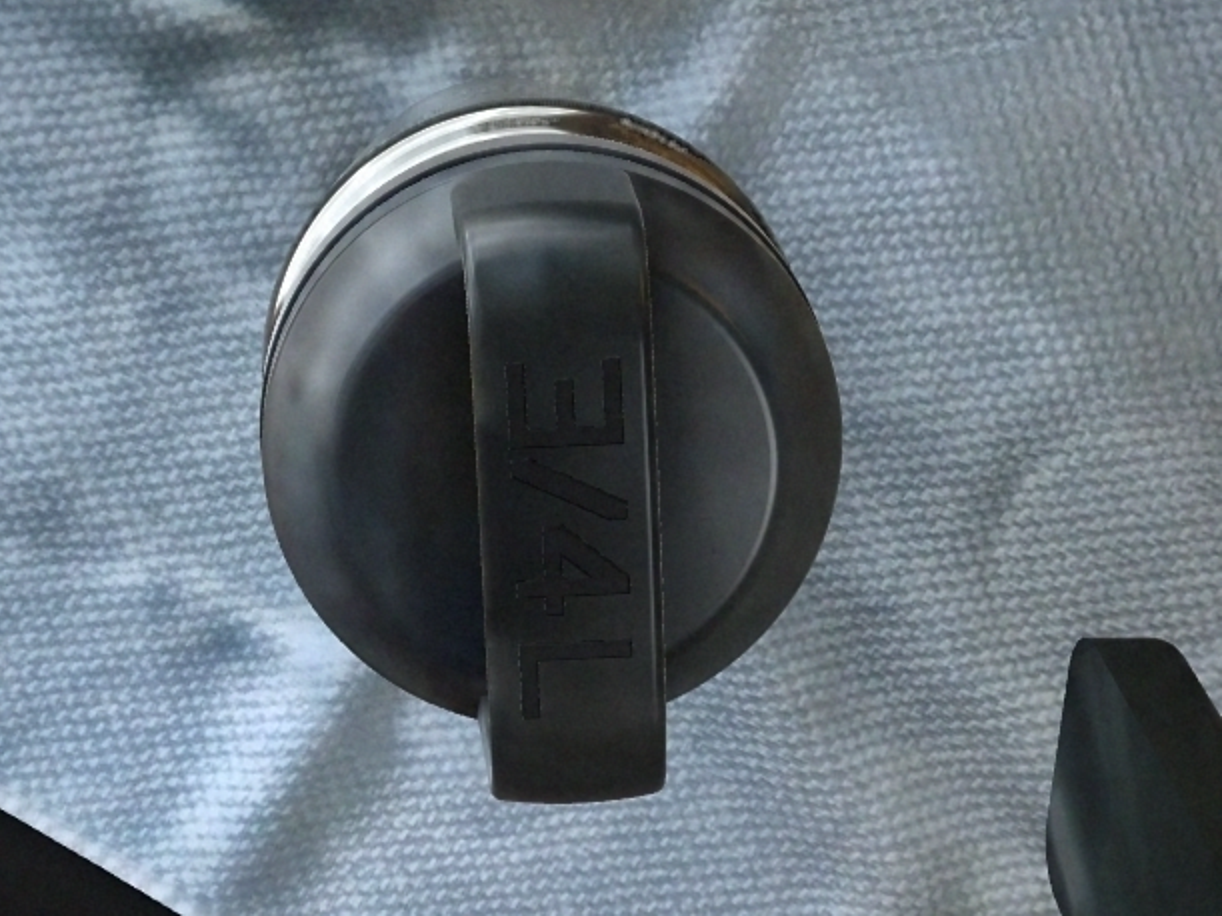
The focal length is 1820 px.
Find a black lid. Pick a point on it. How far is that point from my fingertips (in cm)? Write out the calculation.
Where the fingertips would meet: pixel (459, 653), depth ≈ 14.4 cm
Black lid: pixel (569, 315), depth ≈ 19.1 cm
Forward = object depth − fingertip depth = 19.1 − 14.4 = 4.7 cm
Right of the fingertips ≈ 1.2 cm
Down from the fingertips ≈ -2.7 cm
Distance = √(forward² + right² + down²) = √(4.7² + 1.2² + (-2.7)²) = 5.6 cm
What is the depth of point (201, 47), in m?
0.460
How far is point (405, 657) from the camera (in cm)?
22.9
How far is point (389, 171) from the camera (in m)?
0.276
